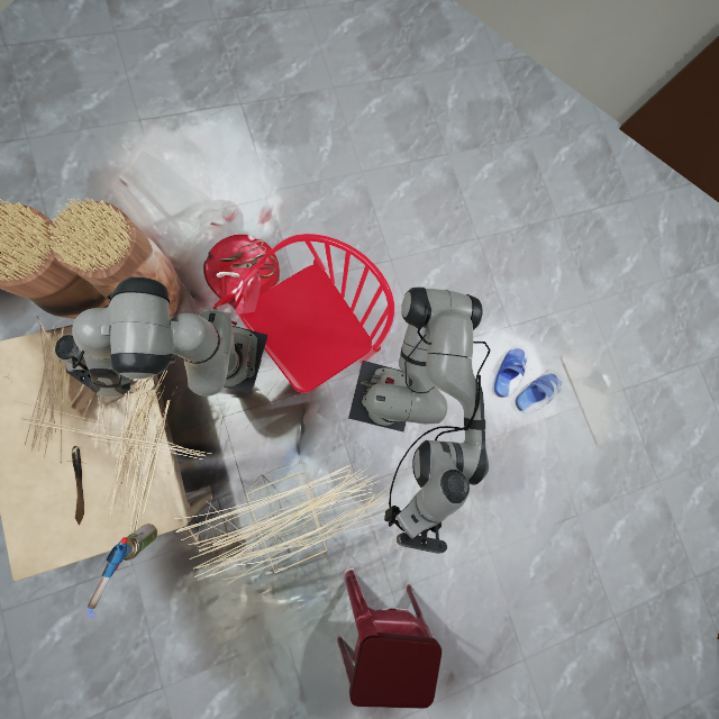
please estimate depth for the blowtorch at (x=146, y=534)
Answer:
1.33 m
Now find how far the surface at (x=512, y=372) is from the blowtorch at (x=146, y=534).
Answer:
1.72 m
When you look at this photo, can you tell me which of the two, the blue slipper at (x=506, y=373) or the black handled knife at (x=76, y=451), is positioned farther away from the camera that took it?
Answer:
the blue slipper
Which is closest to the camera between the surface at (x=512, y=372) and the surface at (x=364, y=603)?
Answer:
the surface at (x=364, y=603)
Distance from camera: which is greater, the dark red plastic stool at (x=403, y=645) or the surface at (x=148, y=345)?
Answer:
the dark red plastic stool at (x=403, y=645)
Which sits further from the lens, the surface at (x=436, y=409) or the surface at (x=165, y=265)?
Answer:
the surface at (x=165, y=265)
